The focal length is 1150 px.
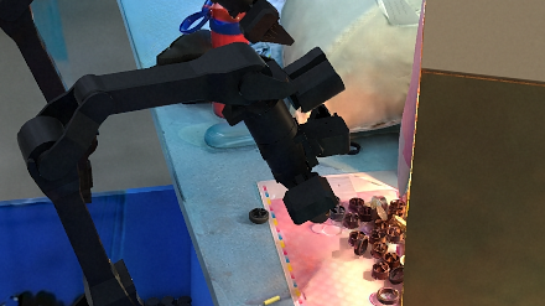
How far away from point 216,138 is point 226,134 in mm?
19

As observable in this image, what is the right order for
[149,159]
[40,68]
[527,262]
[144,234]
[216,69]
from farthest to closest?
[149,159] > [144,234] > [40,68] > [527,262] > [216,69]

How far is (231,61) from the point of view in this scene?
4.488 feet

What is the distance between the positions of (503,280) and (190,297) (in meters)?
1.260

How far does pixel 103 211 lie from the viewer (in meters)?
2.549

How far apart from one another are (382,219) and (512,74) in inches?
19.62

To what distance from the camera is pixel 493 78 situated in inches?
55.14

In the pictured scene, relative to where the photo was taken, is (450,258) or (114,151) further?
(114,151)

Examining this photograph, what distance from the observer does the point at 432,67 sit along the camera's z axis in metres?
1.413

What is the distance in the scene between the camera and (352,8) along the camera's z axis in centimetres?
207.8

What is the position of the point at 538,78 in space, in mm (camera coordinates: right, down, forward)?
(323, -90, 1394)

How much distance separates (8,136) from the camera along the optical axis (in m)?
3.324

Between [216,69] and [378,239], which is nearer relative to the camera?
[216,69]

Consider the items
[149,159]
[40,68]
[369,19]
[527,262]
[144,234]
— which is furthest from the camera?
[149,159]

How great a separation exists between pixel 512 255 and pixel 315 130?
0.315 m

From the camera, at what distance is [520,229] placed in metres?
1.501

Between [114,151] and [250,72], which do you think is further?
[114,151]

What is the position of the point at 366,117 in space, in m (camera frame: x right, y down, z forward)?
(0.166, -0.064, 2.040)

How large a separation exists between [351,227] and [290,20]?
56.7 cm

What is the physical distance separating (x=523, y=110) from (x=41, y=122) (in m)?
0.583

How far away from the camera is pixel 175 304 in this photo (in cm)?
269.6

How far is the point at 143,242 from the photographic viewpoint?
2.612m

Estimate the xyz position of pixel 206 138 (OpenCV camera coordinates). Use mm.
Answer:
(-118, -26, 2047)
